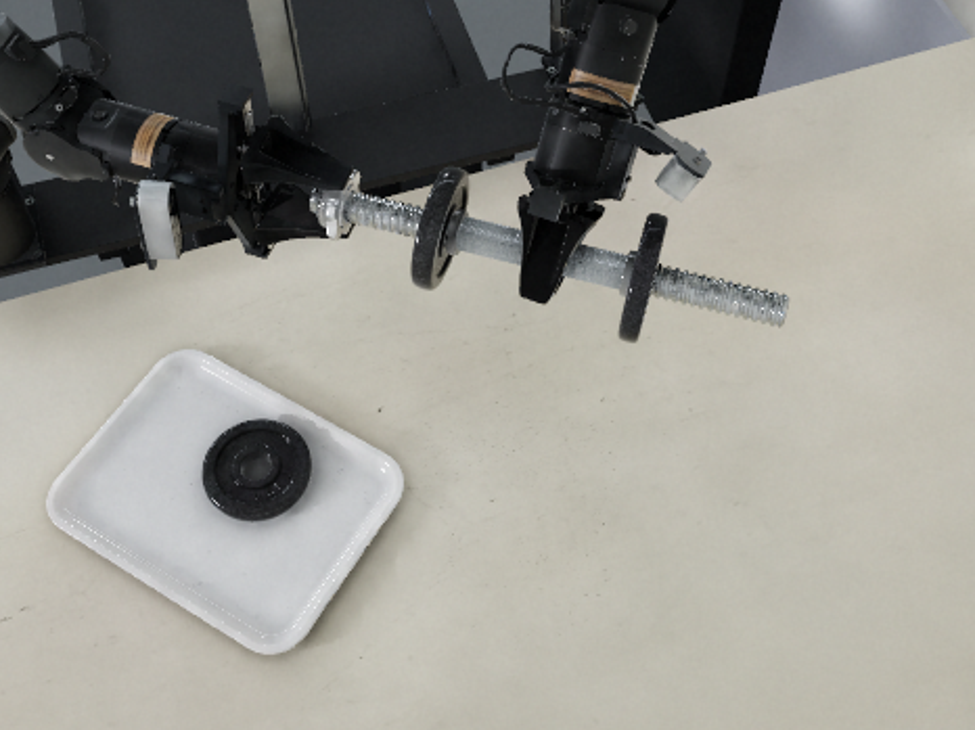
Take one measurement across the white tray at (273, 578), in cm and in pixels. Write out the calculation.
Actual size ≈ 19.9 cm
Opposite edges: (161, 593), (286, 397)
Size in the image = √((286 − 161)² + (593 − 397)²) = 232 px
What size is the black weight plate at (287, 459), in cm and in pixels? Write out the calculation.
Actual size ≈ 9.5 cm
Opposite edges: (217, 510), (297, 430)
Size in the image = √((297 − 217)² + (510 − 430)²) = 113 px
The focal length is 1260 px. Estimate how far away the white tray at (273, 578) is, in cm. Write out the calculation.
Depth = focal length × actual size / size in the image = 1260 × 19.9 / 232 = 108.1 cm
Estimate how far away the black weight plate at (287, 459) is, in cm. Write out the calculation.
Depth = focal length × actual size / size in the image = 1260 × 9.5 / 113 = 105.9 cm
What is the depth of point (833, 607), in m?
1.04
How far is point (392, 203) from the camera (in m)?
0.93
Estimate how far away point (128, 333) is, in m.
1.18
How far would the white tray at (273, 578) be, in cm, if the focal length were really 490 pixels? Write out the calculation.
Depth = focal length × actual size / size in the image = 490 × 19.9 / 232 = 42.0 cm
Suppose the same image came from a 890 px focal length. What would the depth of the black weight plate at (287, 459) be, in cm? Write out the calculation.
Depth = focal length × actual size / size in the image = 890 × 9.5 / 113 = 74.8 cm
